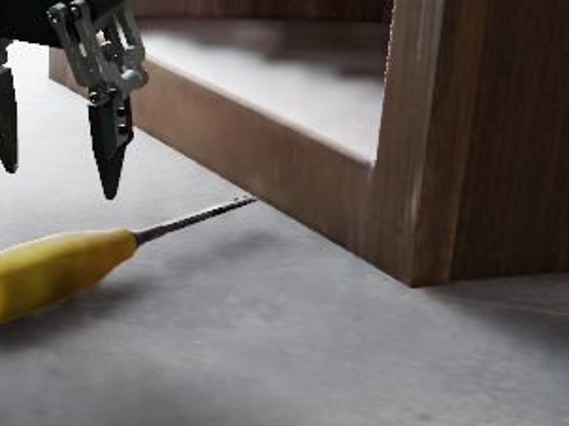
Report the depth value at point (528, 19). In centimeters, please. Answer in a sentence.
It's 82.2 centimetres away.
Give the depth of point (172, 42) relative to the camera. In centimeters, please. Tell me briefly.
124.2 centimetres from the camera.
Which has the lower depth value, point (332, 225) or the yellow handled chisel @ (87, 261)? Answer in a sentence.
The yellow handled chisel @ (87, 261) is closest.
